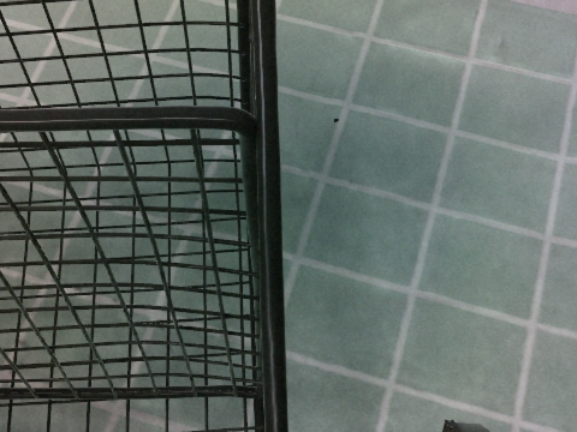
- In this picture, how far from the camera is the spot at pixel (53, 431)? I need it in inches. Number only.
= 11.9
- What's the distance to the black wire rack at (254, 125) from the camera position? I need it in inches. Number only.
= 5.3
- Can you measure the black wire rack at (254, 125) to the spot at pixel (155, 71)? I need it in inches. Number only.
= 10.0
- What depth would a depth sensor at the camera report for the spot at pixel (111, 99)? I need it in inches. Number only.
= 14.6
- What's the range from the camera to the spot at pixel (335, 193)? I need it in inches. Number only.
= 13.7
